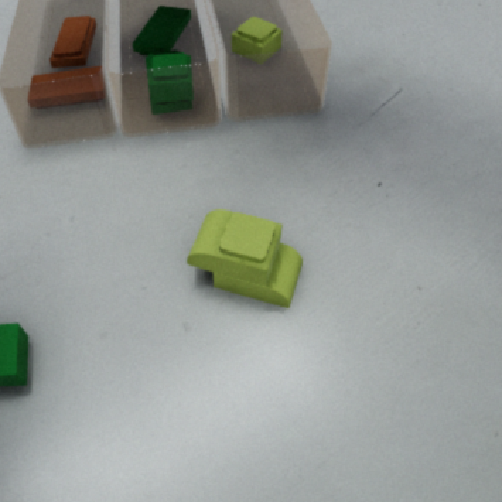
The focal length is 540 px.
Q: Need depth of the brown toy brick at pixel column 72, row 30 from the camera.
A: About 0.475 meters from the camera.
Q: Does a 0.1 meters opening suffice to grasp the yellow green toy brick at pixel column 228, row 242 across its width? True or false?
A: True
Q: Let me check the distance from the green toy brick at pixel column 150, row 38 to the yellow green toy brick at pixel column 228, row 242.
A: Roughly 0.237 meters in a straight line.
